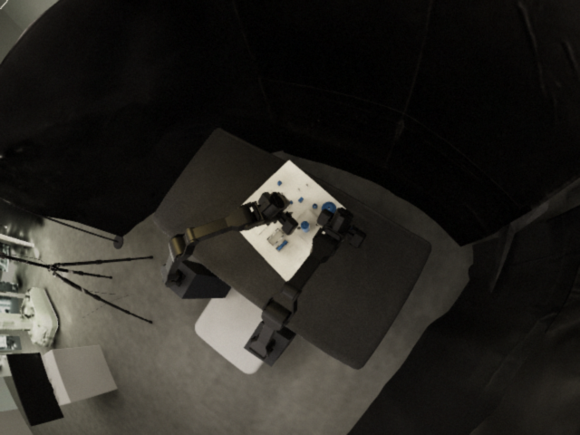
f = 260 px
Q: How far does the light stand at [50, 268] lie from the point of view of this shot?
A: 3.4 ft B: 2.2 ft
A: A: 3.4 ft
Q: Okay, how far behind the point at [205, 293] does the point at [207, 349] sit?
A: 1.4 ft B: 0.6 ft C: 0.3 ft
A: A: 1.4 ft
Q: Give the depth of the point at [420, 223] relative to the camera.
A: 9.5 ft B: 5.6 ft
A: B: 5.6 ft
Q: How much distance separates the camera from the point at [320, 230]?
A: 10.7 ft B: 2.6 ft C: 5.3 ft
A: B: 2.6 ft
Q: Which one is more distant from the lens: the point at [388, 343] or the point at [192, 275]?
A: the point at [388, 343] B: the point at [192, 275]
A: A: the point at [388, 343]
